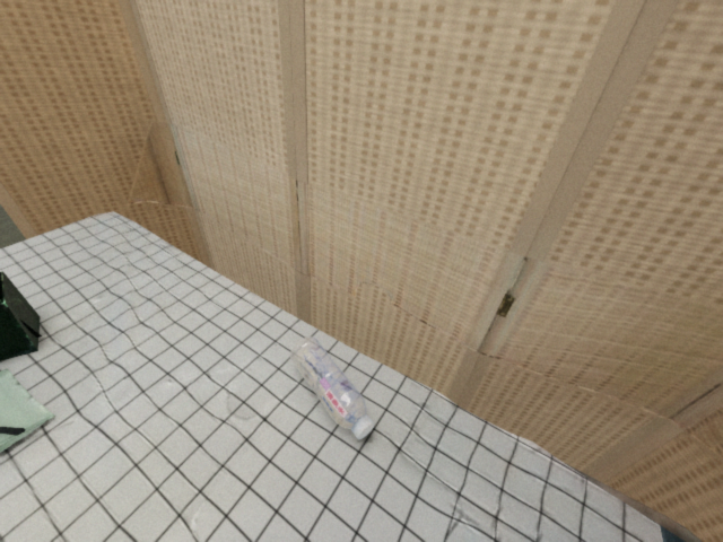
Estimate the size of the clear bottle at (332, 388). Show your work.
Physical span ≈ 16.0 cm
Edges: (296, 343), (357, 419)
Span in the image = √((357 − 296)² + (419 − 343)²) = 97 px
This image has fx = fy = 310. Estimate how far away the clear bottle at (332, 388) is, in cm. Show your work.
Distance from the camera = focal length × physical span ÷ span in the image = 310 × 16.0 ÷ 97 = 51.1 cm
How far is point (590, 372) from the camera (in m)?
0.677
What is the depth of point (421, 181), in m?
0.579
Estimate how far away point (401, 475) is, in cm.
43.2
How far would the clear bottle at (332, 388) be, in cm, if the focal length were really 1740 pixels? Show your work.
Distance from the camera = focal length × physical span ÷ span in the image = 1740 × 16.0 ÷ 97 = 287.0 cm
